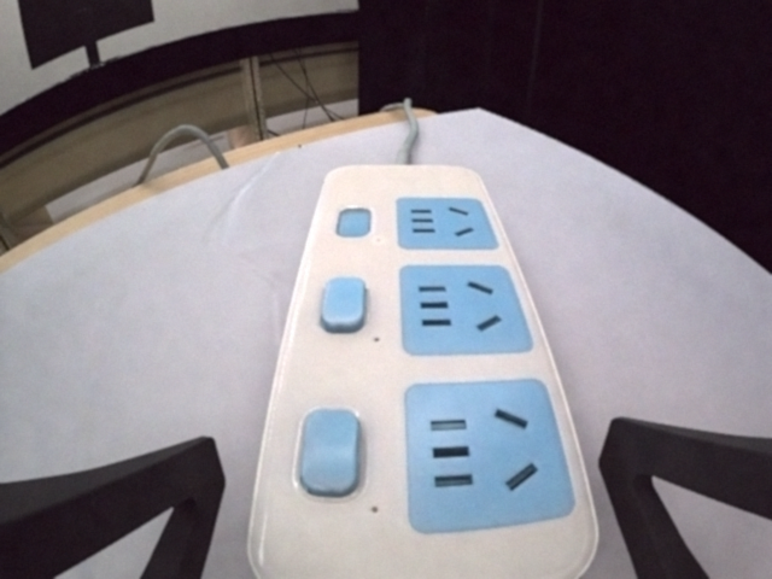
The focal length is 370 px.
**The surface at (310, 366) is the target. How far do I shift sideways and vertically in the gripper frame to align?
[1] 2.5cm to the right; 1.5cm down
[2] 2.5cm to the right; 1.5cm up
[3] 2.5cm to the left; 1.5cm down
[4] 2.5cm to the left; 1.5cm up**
4

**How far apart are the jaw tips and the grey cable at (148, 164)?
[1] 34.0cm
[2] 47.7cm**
1

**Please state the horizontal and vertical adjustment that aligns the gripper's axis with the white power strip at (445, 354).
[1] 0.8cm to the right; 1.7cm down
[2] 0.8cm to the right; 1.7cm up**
2

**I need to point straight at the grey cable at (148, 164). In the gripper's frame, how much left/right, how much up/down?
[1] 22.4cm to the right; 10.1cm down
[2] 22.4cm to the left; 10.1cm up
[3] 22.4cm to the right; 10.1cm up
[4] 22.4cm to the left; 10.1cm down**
2

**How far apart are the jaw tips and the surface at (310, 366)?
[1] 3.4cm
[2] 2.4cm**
1

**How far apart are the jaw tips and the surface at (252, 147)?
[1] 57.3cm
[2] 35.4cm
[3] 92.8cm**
2

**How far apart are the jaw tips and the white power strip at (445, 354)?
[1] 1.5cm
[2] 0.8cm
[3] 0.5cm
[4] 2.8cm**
4

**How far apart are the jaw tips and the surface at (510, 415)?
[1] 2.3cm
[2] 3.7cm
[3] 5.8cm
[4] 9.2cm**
1

